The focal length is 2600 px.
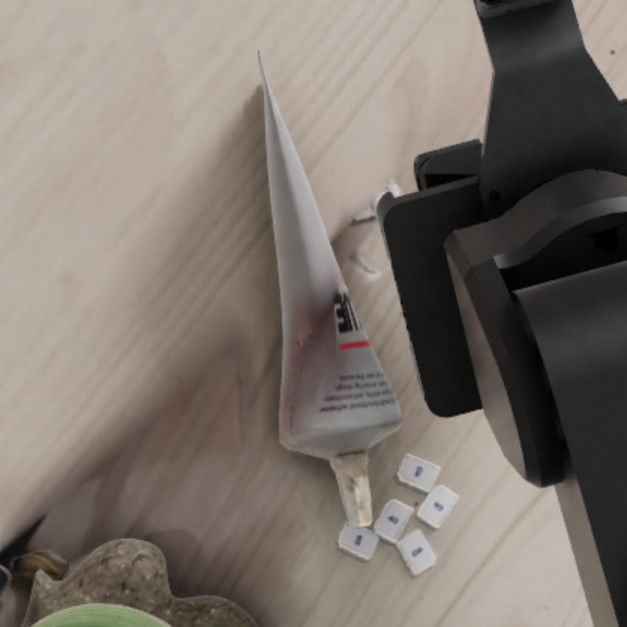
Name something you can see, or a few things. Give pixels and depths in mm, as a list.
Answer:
- grey glue tube (347, 387): 799 mm
- white sim card (440, 497): 836 mm

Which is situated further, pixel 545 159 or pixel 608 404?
pixel 545 159

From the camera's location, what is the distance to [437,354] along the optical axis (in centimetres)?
71.8

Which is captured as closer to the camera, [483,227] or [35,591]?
[483,227]

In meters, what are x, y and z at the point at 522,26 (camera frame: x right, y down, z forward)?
(0.056, -0.076, 0.690)

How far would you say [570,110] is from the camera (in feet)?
2.281

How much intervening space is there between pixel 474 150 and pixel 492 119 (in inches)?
1.29

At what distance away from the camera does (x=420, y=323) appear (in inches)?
28.12

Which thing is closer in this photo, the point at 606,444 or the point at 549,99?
the point at 606,444

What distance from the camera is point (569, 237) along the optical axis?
2.157 feet

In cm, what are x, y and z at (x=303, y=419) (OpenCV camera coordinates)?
(-0.3, 3.3, 80.7)

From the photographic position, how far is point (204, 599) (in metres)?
0.825

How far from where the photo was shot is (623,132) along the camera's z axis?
2.293 ft

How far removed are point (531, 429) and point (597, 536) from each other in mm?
31

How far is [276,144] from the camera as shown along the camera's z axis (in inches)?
31.26

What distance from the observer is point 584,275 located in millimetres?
633

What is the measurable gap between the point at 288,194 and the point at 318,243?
1.8 centimetres

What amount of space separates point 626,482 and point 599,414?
0.017 meters
